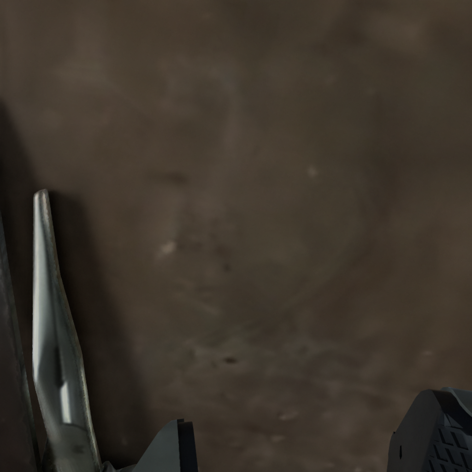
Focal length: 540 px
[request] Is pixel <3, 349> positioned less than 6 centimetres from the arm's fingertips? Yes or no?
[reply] no
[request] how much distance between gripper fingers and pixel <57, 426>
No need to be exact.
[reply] 12 centimetres
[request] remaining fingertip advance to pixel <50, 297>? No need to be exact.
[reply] 7 centimetres
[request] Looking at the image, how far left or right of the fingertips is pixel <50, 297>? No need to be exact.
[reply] left: 7 centimetres
